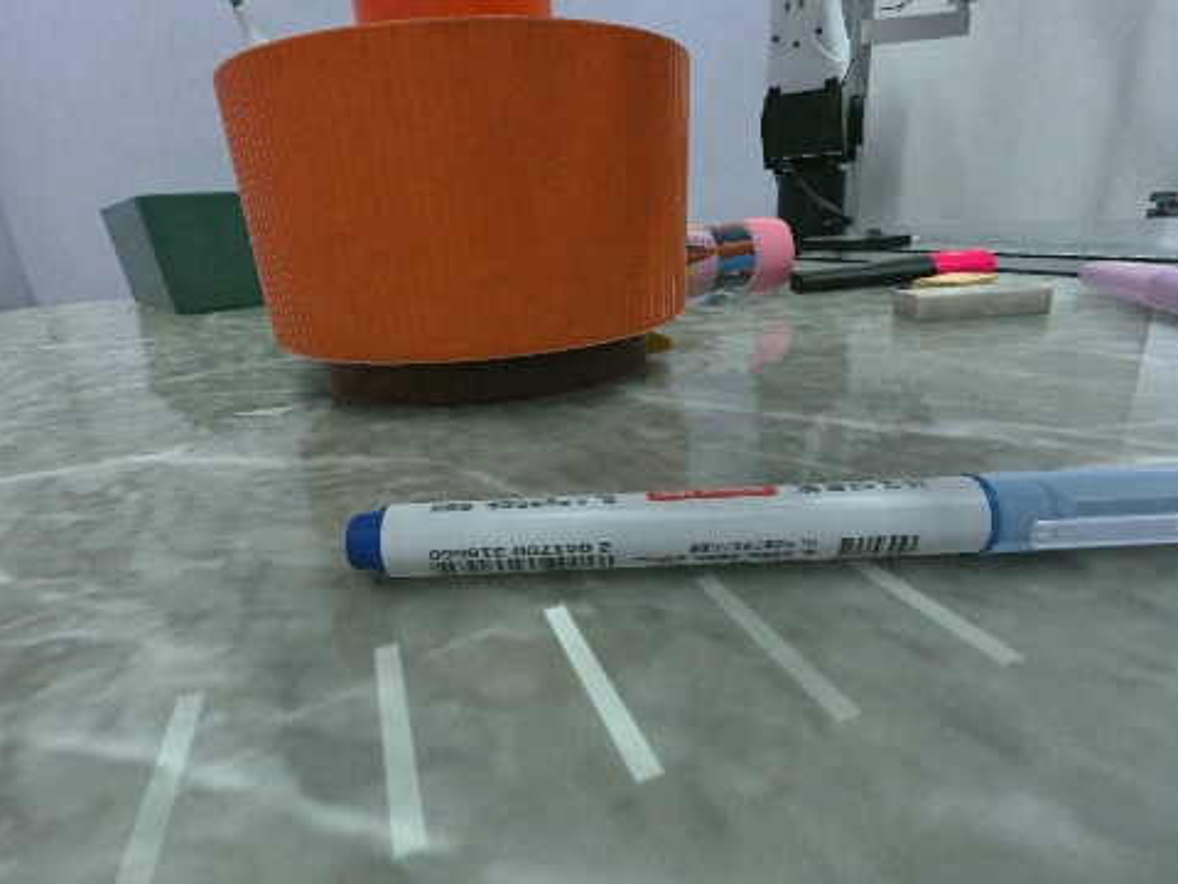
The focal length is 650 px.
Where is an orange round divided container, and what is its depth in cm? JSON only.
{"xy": [462, 209], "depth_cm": 16.1}
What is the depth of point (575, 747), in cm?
6.7
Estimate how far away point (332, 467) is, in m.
0.152
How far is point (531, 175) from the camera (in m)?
0.161
